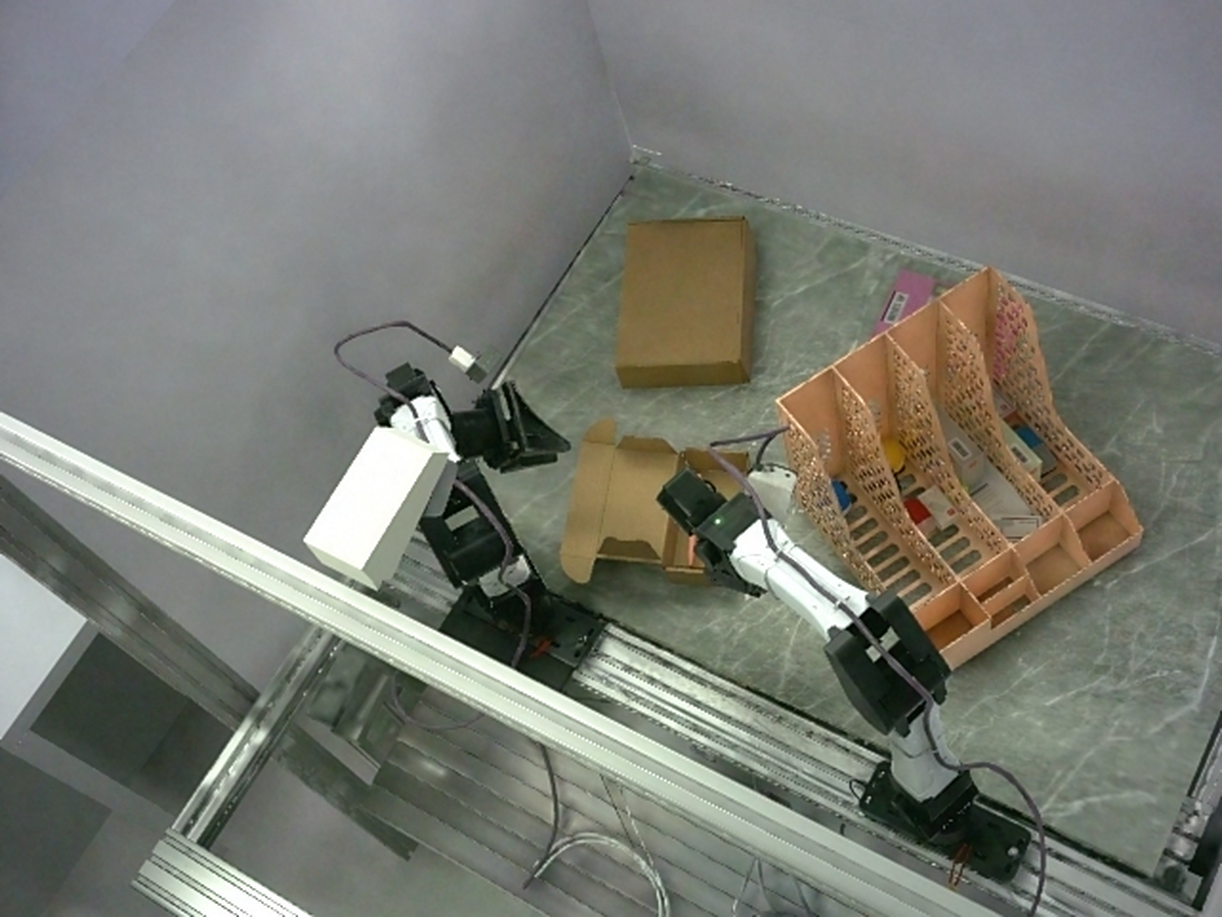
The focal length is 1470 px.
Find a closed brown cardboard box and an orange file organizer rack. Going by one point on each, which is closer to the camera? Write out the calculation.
Closed brown cardboard box: at (674, 297), depth ≈ 217.8 cm
Orange file organizer rack: at (881, 365), depth ≈ 188.5 cm
Depths: 188.5 < 217.8
Closer: orange file organizer rack
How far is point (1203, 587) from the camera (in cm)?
187.5
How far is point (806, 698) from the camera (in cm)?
190.8
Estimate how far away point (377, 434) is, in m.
1.015
